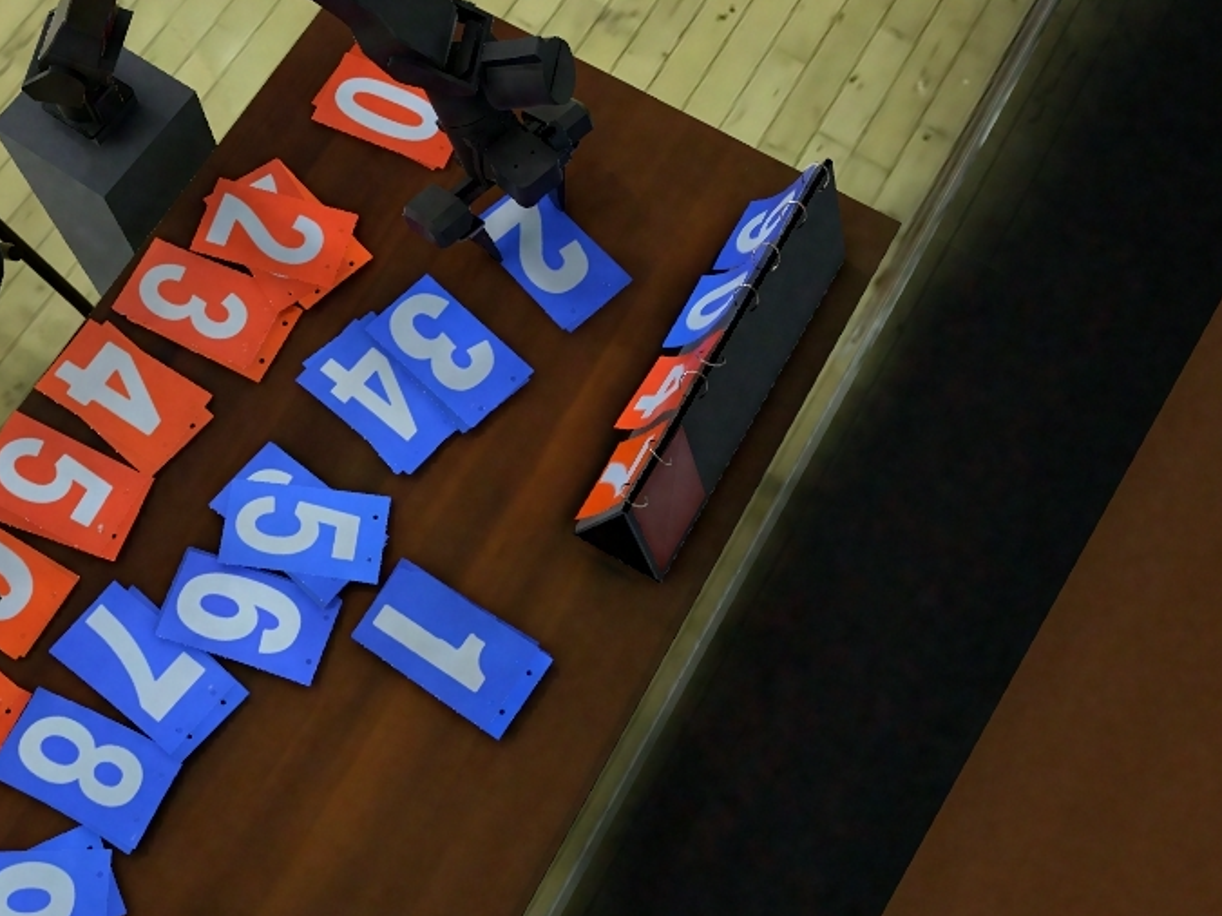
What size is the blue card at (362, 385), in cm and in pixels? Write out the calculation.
Actual size ≈ 13.9 cm
Edge pixels: (325, 348), (430, 453)
Size in pixels = √((430 − 325)² + (453 − 348)²) = 148 px
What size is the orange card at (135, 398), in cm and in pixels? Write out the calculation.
Actual size ≈ 13.7 cm
Edge pixels: (63, 353), (185, 430)
Size in pixels = √((185 − 63)² + (430 − 353)²) = 144 px
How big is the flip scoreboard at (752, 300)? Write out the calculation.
Actual size ≈ 39.0 cm
Edge pixels: (608, 555), (832, 161)
Size in pixels = √((832 − 608)² + (555 − 161)²) = 453 px
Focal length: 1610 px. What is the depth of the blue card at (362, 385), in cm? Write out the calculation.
Distance = focal length × actual size ÷ size in pixels = 1610 × 13.9 ÷ 148 = 151.2 cm
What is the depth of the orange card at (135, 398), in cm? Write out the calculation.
Distance = focal length × actual size ÷ size in pixels = 1610 × 13.7 ÷ 144 = 153.2 cm
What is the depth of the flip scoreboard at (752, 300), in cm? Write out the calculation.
Distance = focal length × actual size ÷ size in pixels = 1610 × 39.0 ÷ 453 = 138.6 cm
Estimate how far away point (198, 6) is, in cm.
249.0
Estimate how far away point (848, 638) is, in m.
2.120
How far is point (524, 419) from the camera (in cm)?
144.4
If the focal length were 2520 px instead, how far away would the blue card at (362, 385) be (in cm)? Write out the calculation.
Distance = focal length × actual size ÷ size in pixels = 2520 × 13.9 ÷ 148 = 236.7 cm
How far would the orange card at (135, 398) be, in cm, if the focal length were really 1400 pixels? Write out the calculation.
Distance = focal length × actual size ÷ size in pixels = 1400 × 13.7 ÷ 144 = 133.2 cm
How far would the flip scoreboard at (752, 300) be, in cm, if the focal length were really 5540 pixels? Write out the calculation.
Distance = focal length × actual size ÷ size in pixels = 5540 × 39.0 ÷ 453 = 477.0 cm
